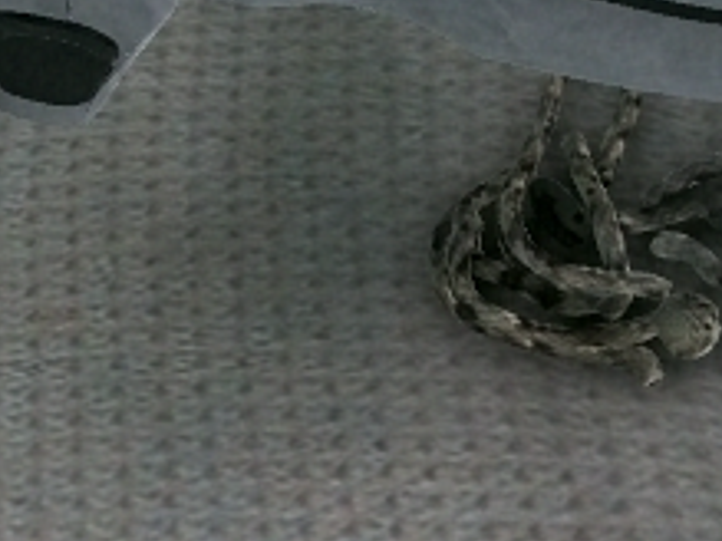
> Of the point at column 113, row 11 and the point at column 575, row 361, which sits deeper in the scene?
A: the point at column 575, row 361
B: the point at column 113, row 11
A: the point at column 575, row 361
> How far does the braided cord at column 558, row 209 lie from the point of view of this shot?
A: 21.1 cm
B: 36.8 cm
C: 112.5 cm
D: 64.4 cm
B: 36.8 cm
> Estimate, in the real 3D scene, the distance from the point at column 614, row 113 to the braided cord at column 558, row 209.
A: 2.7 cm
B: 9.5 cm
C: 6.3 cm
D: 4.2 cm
D: 4.2 cm
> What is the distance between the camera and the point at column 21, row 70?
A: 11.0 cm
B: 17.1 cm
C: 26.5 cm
C: 26.5 cm
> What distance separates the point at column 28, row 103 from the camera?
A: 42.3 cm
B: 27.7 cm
B: 27.7 cm
